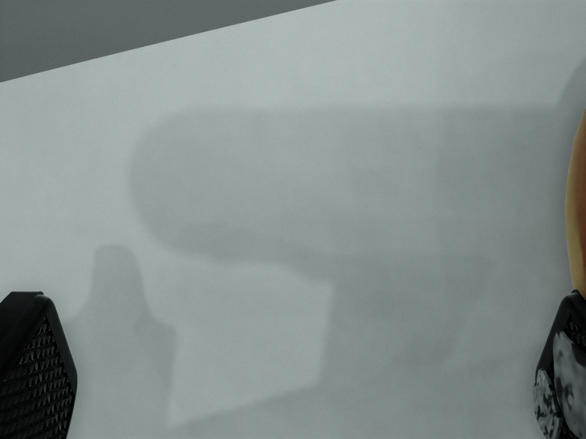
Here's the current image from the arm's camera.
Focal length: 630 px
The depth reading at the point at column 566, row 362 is 0.088 metres.
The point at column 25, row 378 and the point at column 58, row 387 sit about 0.012 metres from each other.
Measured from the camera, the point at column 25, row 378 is 0.083 metres away.
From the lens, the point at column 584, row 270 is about 0.086 metres away.
